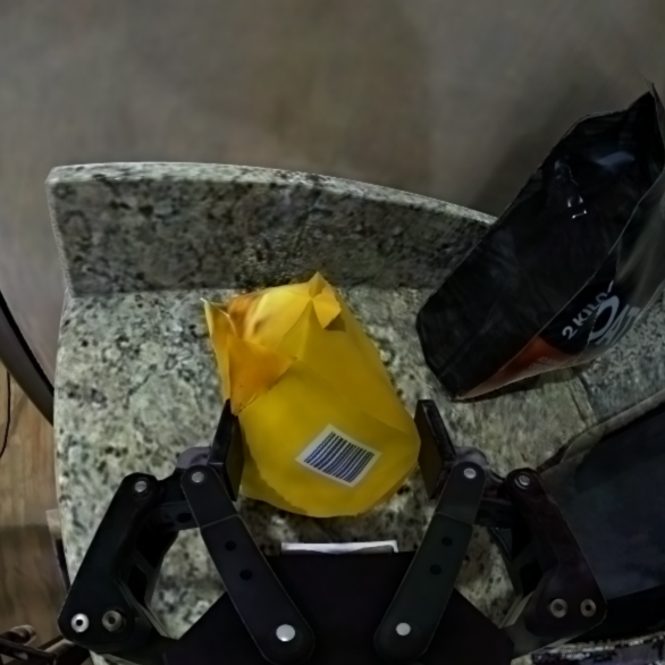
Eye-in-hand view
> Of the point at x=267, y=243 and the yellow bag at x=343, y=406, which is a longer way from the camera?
The point at x=267, y=243.
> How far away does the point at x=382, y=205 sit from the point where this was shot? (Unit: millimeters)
256 mm.
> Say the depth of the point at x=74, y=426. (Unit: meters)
0.167 m.
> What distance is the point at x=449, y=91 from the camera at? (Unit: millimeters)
198 mm.
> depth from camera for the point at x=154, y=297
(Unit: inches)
9.7 in.
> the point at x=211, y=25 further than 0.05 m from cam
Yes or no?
Yes.
